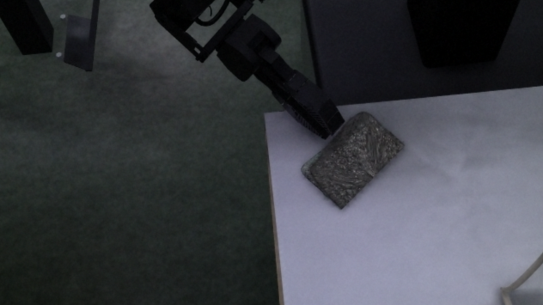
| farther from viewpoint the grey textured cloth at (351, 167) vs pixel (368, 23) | pixel (368, 23) |
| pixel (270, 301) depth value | 149cm |
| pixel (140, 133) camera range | 170cm |
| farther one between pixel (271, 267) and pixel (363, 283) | pixel (271, 267) |
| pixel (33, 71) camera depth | 180cm |
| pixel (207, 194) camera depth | 161cm |
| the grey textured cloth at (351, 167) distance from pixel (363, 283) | 16cm |
